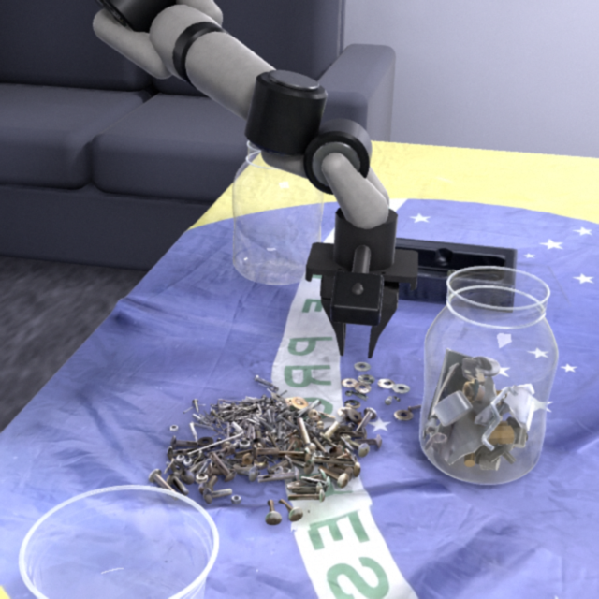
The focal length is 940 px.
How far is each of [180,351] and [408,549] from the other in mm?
357

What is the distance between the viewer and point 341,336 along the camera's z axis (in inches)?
35.35

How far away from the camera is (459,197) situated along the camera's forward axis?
1.402 metres

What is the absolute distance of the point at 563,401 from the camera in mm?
882

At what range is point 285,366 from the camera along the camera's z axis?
931 mm

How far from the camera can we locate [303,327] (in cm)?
100.9

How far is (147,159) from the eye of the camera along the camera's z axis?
2.724 m

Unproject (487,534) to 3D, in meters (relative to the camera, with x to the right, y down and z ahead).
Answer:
(0.140, 0.176, 0.705)

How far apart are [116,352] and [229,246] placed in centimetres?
30.2

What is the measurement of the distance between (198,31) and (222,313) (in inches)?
11.82

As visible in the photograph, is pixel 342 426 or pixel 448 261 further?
pixel 448 261

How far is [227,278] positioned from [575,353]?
1.332 feet

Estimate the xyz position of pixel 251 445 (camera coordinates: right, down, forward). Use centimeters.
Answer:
(-4.1, 12.4, 80.0)

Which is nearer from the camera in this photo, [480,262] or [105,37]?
[105,37]

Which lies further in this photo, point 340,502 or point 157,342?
point 157,342

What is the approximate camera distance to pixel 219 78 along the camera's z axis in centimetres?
86.9

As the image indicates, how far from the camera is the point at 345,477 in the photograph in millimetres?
750

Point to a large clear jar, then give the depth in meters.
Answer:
(473,376), 0.707 meters
